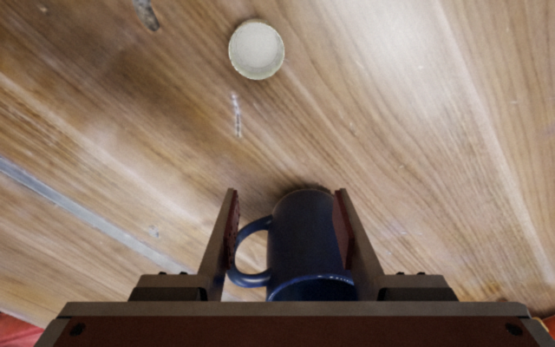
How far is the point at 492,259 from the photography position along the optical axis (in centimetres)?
38.1

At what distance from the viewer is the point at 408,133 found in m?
0.275

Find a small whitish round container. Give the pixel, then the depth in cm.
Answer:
(263, 46), 22.9 cm

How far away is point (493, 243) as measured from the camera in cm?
36.3

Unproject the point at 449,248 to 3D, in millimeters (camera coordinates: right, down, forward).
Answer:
(200, 87, 368)

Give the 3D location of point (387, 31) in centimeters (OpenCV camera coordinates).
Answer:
(7.8, -10.1, 22.5)

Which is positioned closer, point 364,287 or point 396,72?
point 364,287

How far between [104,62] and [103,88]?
2.2 cm

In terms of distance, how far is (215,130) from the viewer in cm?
27.2

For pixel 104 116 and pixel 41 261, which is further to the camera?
pixel 41 261

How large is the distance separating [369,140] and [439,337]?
0.670ft

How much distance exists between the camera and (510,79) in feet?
0.809

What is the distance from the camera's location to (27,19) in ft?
0.717

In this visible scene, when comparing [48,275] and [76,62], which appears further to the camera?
[48,275]

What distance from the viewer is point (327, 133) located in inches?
10.80

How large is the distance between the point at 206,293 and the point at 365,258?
0.067 meters

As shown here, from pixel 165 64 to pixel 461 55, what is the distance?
222 mm

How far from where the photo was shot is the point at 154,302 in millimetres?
104
